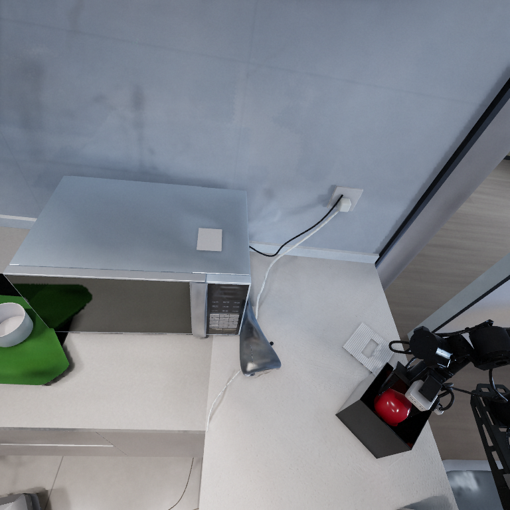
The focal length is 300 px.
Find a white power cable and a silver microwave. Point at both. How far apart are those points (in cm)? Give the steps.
White power cable: pixel (344, 206), depth ≈ 89.8 cm
Silver microwave: pixel (162, 254), depth ≈ 66.9 cm
Difference across the image ≈ 50.5 cm
Depth difference = 89.8 - 66.9 = 22.9 cm
Straight-line distance = √(difference across the image² + depth difference²) = √(50.5² + 22.9²) = 55.4 cm
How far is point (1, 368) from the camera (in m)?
0.684
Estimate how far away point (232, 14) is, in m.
0.575
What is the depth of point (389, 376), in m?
0.675
